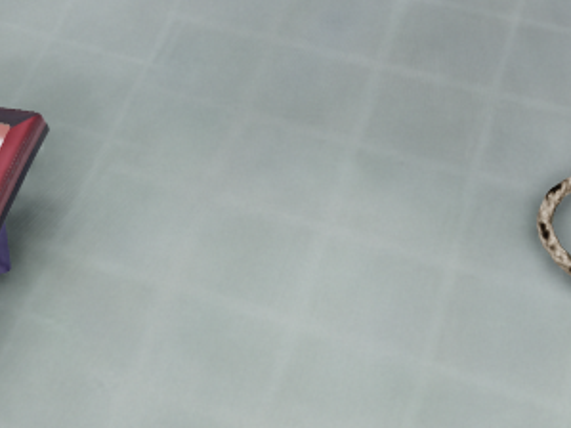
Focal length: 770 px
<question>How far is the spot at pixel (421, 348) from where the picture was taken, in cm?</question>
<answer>26.8 cm</answer>
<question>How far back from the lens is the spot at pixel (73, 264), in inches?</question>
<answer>11.3 in</answer>
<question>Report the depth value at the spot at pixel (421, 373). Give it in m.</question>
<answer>0.264 m</answer>
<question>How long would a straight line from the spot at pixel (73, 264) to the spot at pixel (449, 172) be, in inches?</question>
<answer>5.7 in</answer>
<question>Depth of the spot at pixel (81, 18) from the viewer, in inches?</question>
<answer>13.2 in</answer>
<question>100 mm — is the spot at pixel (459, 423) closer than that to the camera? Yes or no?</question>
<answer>No</answer>
